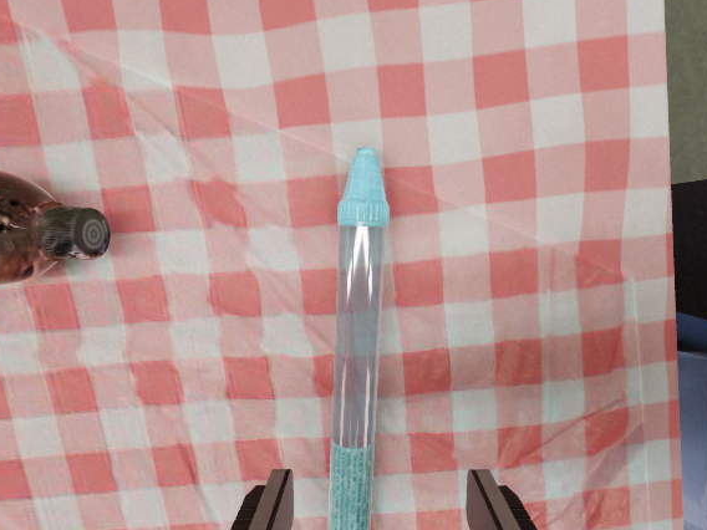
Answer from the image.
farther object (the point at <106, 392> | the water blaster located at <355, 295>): The point at <106, 392>
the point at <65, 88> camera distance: 238 mm
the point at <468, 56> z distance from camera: 227 mm
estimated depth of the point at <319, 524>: 261 mm
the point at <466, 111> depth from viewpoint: 230 mm
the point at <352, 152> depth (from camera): 235 mm
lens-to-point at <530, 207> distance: 234 mm
